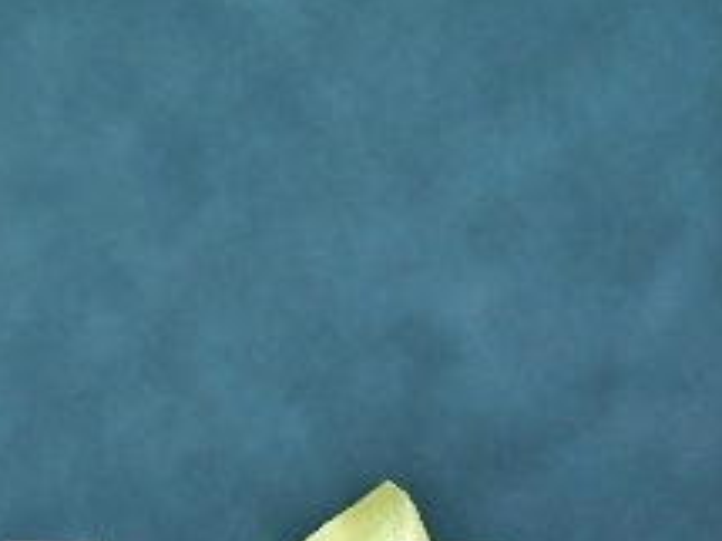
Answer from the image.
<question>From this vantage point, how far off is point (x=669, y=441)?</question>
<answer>39.8cm</answer>
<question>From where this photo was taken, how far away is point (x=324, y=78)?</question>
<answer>40.2cm</answer>
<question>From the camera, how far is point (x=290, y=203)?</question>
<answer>40.1cm</answer>
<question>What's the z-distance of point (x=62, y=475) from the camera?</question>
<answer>40.2cm</answer>
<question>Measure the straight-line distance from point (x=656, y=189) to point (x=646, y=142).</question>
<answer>0.8cm</answer>
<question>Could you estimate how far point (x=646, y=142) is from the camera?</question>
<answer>39.9cm</answer>
